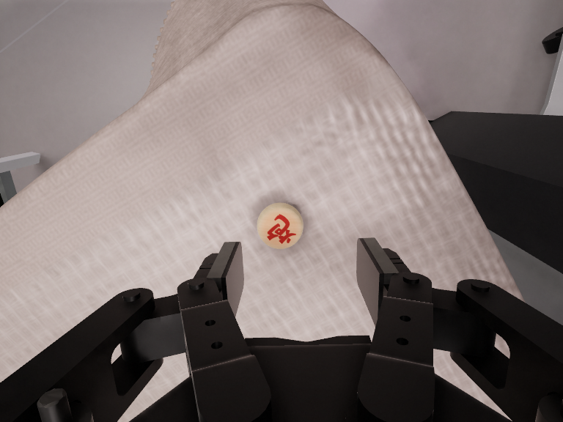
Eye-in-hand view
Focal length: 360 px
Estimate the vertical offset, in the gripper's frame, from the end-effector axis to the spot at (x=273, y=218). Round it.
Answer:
1 centimeter up.
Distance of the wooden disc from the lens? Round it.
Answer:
Approx. 19 centimeters.
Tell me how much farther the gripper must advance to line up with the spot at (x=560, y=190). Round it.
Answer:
Approx. 23 centimeters.
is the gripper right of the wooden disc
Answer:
Yes.
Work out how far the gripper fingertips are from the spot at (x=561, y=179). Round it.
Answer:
Approx. 38 centimeters.
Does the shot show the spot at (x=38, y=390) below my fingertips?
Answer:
Yes.
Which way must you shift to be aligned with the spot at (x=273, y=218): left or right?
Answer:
Left.
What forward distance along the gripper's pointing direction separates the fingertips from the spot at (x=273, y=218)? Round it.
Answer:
Approx. 3 centimeters.
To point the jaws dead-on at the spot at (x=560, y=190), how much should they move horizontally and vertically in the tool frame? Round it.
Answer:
It's 28 centimeters right and 2 centimeters down.
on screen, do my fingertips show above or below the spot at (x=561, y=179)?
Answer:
In the image, the fingertips are below the spot at (x=561, y=179).
